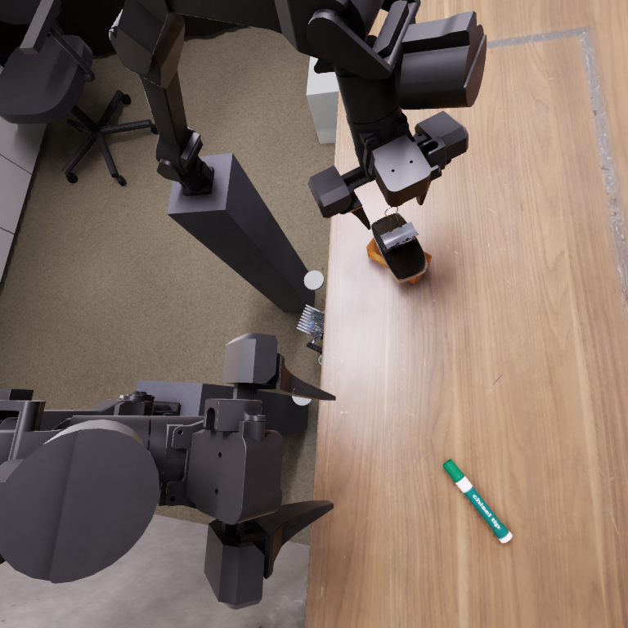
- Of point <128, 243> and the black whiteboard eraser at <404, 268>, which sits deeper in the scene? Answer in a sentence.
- Ranking point <128, 243> and the black whiteboard eraser at <404, 268> by depth, the farther comes out as point <128, 243>.
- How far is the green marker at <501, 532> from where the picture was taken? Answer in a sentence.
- The camera sees the green marker at <501, 532> at a depth of 46.8 centimeters.
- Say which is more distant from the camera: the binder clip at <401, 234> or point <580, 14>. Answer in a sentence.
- Of the binder clip at <401, 234> and point <580, 14>, the one with the larger depth is point <580, 14>.
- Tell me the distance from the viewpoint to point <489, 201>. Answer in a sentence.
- Seen from the camera, point <489, 201> lies at a depth of 60.5 centimeters.
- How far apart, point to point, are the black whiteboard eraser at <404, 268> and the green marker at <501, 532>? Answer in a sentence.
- The Euclidean distance from the black whiteboard eraser at <404, 268> to the green marker at <501, 532> measures 39.2 centimeters.
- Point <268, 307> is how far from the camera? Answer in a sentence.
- Relative to the camera, point <268, 307> sits at a depth of 159.9 centimeters.
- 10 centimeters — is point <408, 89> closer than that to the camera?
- Nope.
